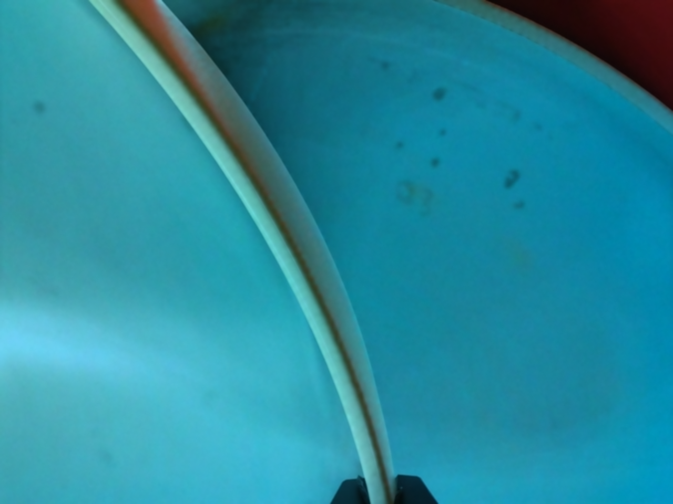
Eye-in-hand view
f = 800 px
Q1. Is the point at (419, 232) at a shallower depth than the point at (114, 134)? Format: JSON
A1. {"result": false}

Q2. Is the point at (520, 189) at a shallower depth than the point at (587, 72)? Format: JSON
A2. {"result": false}

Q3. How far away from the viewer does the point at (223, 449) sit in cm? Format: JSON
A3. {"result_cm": 11.3}

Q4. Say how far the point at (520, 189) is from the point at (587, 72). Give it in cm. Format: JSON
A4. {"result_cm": 3.1}

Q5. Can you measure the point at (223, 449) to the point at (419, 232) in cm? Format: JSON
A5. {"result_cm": 5.2}

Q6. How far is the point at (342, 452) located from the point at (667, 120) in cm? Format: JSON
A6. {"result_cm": 5.9}

